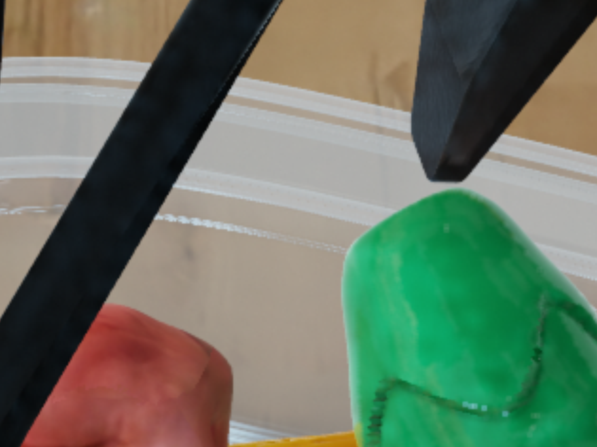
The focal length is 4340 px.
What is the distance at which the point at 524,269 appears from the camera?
0.468m

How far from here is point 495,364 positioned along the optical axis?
0.460m

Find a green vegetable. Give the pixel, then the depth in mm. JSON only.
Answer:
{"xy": [508, 385], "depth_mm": 459}

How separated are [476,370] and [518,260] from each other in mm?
15

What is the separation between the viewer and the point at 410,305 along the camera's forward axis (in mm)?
465

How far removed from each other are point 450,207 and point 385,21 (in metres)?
0.107

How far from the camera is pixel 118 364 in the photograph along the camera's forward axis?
1.543ft

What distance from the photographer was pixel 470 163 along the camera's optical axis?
45.1 centimetres

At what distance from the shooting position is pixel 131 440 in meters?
0.469

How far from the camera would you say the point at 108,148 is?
11.27 inches

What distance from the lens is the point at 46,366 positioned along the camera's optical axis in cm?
28.5

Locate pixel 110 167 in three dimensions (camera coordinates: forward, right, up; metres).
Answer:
(0.286, -0.012, 0.004)

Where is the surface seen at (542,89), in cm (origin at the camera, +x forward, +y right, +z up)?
(56.7, 3.2, 1.7)
